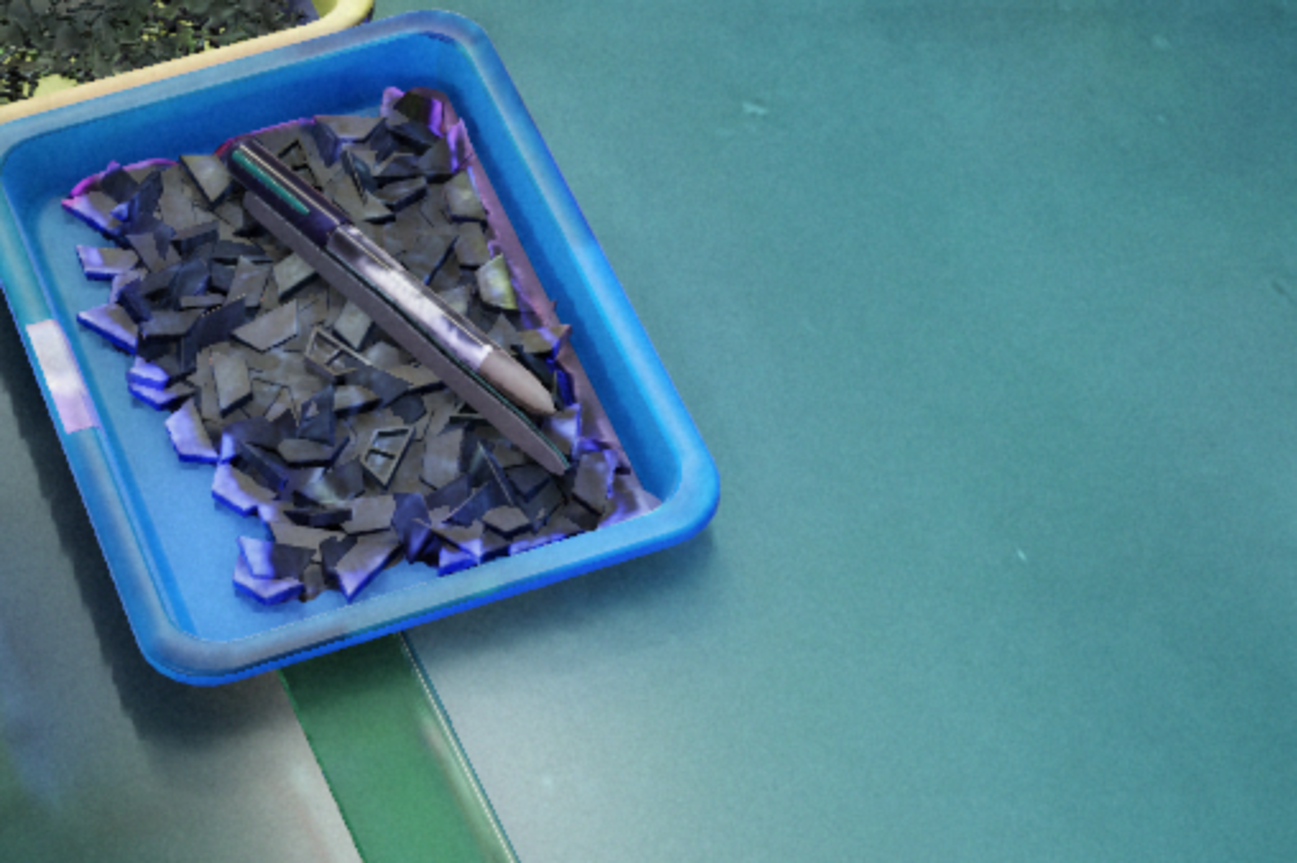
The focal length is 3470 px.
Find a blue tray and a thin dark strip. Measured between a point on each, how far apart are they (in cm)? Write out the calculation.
Blue tray: pixel (19, 180), depth ≈ 111.8 cm
Thin dark strip: pixel (312, 251), depth ≈ 109.4 cm
Difference across the image ≈ 9.9 cm
Depth difference = 111.8 − 109.4 = 2.4 cm
Distance = √(difference across the image² + depth difference²) = √(9.9² + 2.4²) = 10.2 cm
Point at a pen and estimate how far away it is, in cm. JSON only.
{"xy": [486, 363], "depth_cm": 106.1}
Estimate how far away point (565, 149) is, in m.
1.144
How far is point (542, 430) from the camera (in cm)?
105.8
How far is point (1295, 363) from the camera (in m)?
1.082
